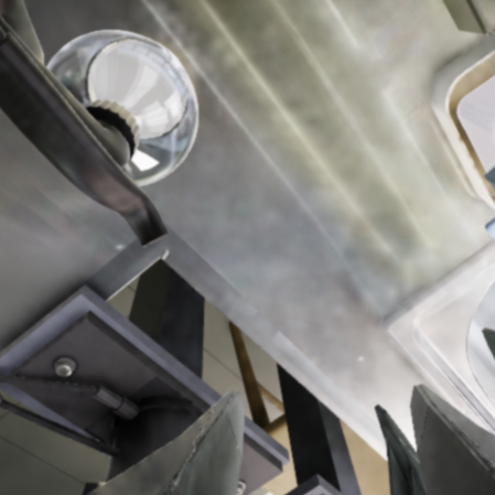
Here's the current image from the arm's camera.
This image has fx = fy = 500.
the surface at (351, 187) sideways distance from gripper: 2.6 centimetres to the right
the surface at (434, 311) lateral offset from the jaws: 10.0 centimetres to the right
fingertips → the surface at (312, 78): 21.7 centimetres
